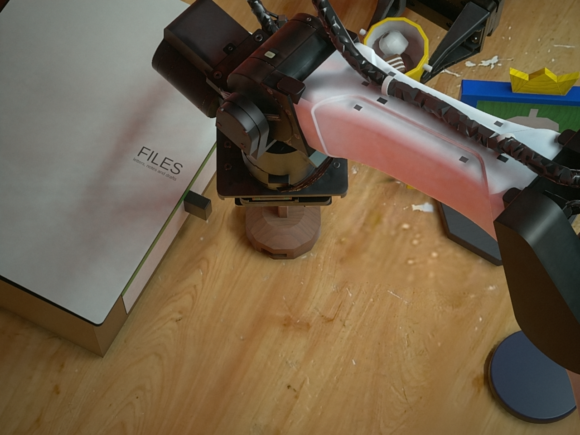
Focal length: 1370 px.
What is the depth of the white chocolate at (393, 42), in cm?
120.6
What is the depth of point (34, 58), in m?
1.216
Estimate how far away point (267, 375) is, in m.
1.176
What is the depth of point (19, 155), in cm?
117.2
